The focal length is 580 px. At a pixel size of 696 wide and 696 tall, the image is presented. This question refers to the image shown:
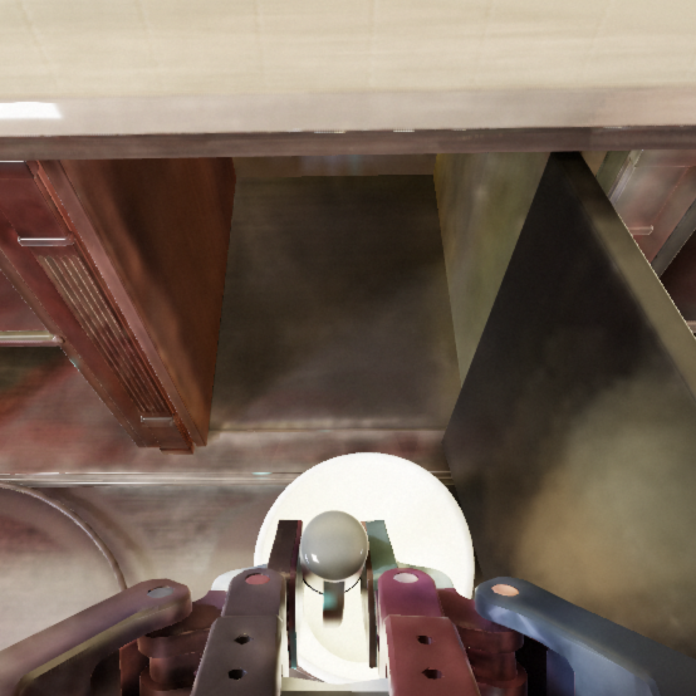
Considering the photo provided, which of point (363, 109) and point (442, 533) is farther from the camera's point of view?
point (442, 533)

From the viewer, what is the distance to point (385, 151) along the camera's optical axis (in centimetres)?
16.7

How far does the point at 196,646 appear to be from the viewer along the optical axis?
108 millimetres

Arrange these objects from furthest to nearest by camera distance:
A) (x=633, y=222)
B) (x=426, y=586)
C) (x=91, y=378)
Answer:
(x=91, y=378) > (x=633, y=222) > (x=426, y=586)

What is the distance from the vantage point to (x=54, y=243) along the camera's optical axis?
0.649 feet

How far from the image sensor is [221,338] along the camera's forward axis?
1.322 feet

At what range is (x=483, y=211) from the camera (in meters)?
0.328

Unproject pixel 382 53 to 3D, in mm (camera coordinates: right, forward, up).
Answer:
(9, 160, 80)

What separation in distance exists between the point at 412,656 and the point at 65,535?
1.038 feet

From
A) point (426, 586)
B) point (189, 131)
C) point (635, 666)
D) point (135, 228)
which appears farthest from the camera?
point (135, 228)

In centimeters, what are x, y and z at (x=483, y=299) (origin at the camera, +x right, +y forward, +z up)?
(7.6, 32.8, 2.7)

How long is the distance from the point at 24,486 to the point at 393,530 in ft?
0.727

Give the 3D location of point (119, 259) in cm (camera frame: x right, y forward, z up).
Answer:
(-8.8, 22.2, 3.4)

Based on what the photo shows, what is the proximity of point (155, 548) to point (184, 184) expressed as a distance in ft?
0.690

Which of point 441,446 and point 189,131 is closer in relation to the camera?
point 189,131

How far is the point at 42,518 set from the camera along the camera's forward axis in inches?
13.48

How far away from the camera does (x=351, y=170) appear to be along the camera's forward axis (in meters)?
0.488

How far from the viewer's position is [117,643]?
98mm

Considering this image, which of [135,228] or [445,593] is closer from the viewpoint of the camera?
[445,593]

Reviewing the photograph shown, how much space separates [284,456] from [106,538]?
116 millimetres

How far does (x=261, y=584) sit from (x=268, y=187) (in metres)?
0.414

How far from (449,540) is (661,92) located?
0.181 meters

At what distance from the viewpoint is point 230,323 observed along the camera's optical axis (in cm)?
41.0
